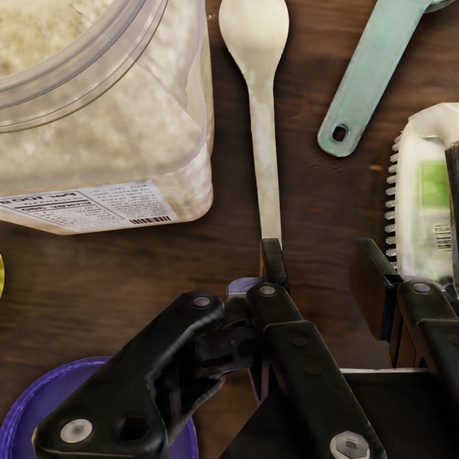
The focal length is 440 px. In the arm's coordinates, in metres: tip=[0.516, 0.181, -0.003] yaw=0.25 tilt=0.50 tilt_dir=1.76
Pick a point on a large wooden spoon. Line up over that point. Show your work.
Large wooden spoon: pixel (254, 51)
Where the gripper would land: (289, 265)
Error right in the image ≈ -0.017 m
Error up in the image ≈ 0.116 m
Image right, in the arm's axes = (cos(yaw), sin(yaw)) = (cos(0.25), sin(0.25)) = (0.969, 0.247)
Image up, in the arm's axes = (-sin(yaw), cos(yaw)) = (-0.247, 0.969)
Move = error right × image right + error up × image up = -0.017 × (0.969, 0.247) + 0.116 × (-0.247, 0.969) = (-0.045, 0.108) m
Target = tip + move = (0.516, 0.181) + (-0.045, 0.108) = (0.471, 0.289) m
Distance to move = √((-0.045)² + 0.108²) = 0.117 m
Lined up before the move (within 0.02 m)? 0.117 ≥ 0.02, so no
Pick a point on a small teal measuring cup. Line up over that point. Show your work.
Small teal measuring cup: pixel (369, 54)
Where the gripper would land: (289, 265)
Error right in the image ≈ 0.040 m
Error up in the image ≈ 0.105 m
Image right, in the arm's axes = (cos(yaw), sin(yaw)) = (cos(0.25), sin(0.25)) = (0.969, 0.247)
Image up, in the arm's axes = (-sin(yaw), cos(yaw)) = (-0.247, 0.969)
Move = error right × image right + error up × image up = 0.040 × (0.969, 0.247) + 0.105 × (-0.247, 0.969) = (0.013, 0.112) m
Target = tip + move = (0.516, 0.181) + (0.013, 0.112) = (0.529, 0.293) m
Distance to move = √(0.013² + 0.112²) = 0.113 m
Lined up before the move (within 0.02 m)? 0.113 ≥ 0.02, so no
